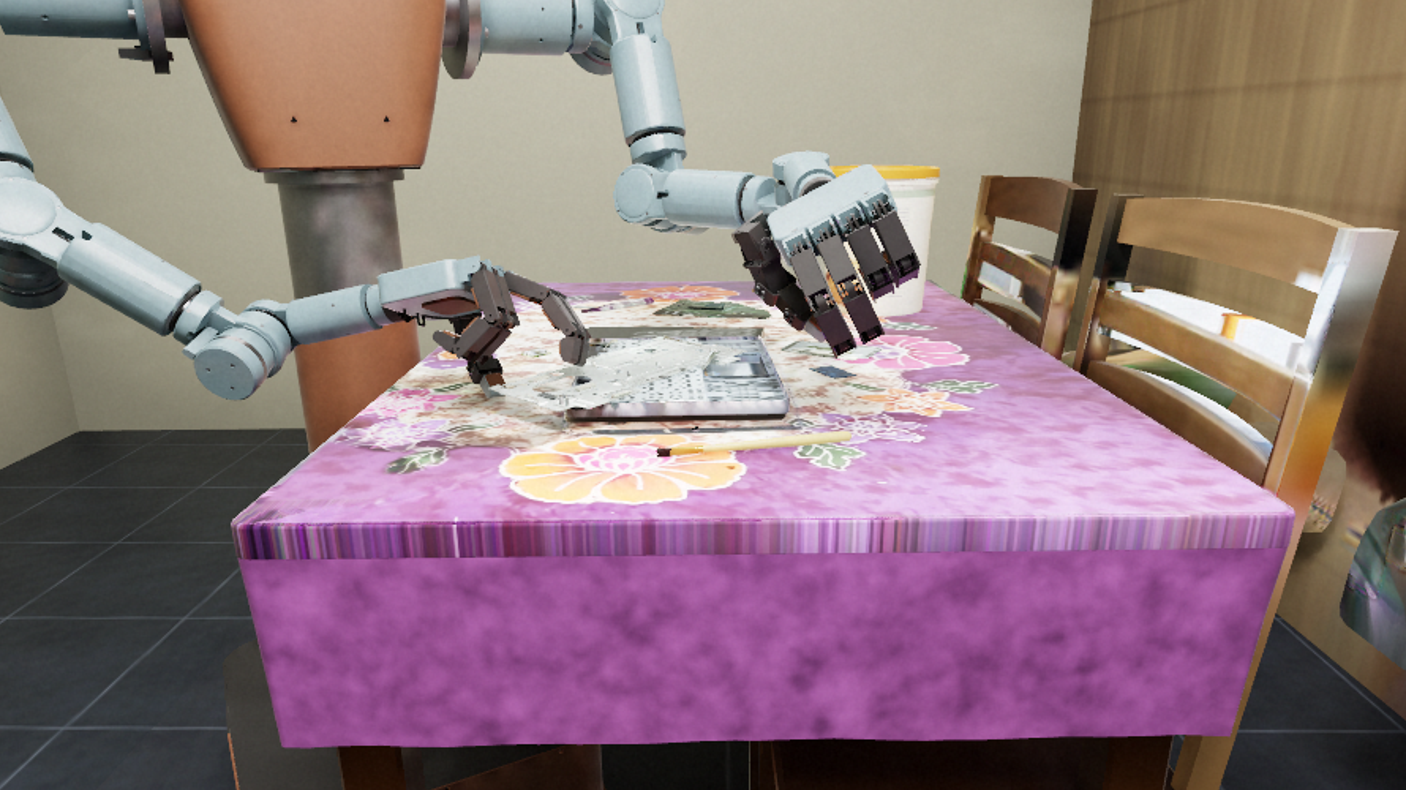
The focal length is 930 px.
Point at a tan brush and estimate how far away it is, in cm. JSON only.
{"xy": [819, 436], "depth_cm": 85.3}
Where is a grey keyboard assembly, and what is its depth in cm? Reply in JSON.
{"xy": [695, 397], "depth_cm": 92.4}
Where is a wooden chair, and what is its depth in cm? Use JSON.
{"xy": [1027, 203], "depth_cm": 145.1}
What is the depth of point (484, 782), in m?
1.206
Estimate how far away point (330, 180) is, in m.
1.093
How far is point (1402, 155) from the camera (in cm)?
173.5
